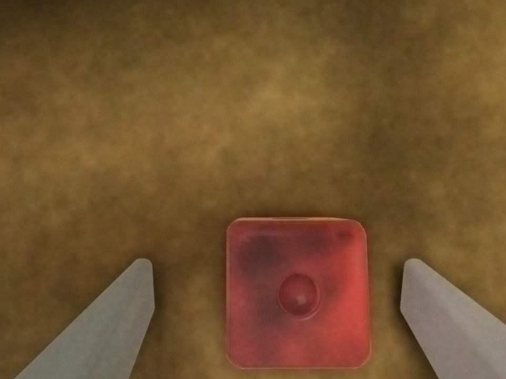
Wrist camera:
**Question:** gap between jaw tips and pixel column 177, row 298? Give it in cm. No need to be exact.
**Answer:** ~3 centimeters

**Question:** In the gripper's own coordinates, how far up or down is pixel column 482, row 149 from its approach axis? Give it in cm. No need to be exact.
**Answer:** 3 centimeters up

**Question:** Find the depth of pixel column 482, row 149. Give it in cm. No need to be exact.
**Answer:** ~13 centimeters

